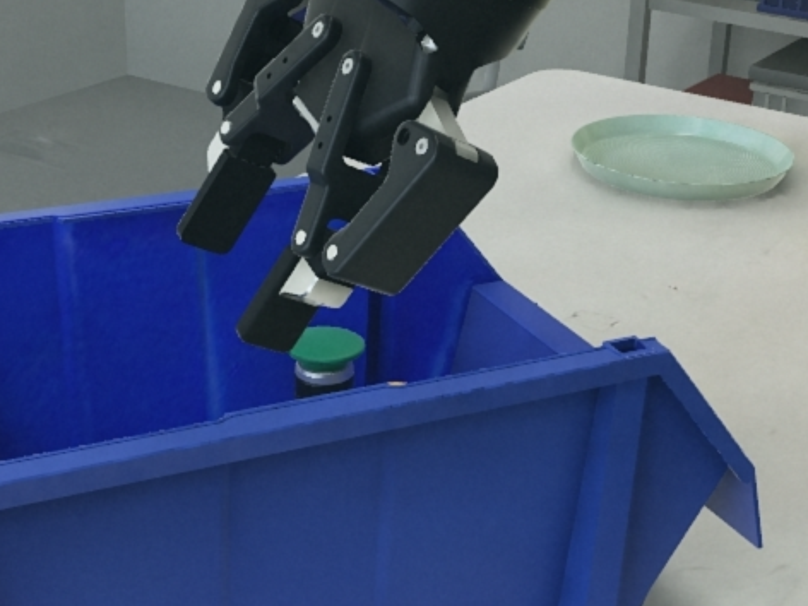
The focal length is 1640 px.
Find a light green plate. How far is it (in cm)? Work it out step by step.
Position in the image: (613, 158)
Opposite edges: (573, 149), (790, 166)
Span in the image = √((790 − 573)² + (166 − 149)²) = 218 px
Real span ≈ 18.4 cm
Distance from the camera = focal length × real span ÷ span in the image = 1640 × 18.4 ÷ 218 = 138.4 cm
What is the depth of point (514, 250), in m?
1.207
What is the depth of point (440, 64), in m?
0.514
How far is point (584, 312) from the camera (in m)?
1.111
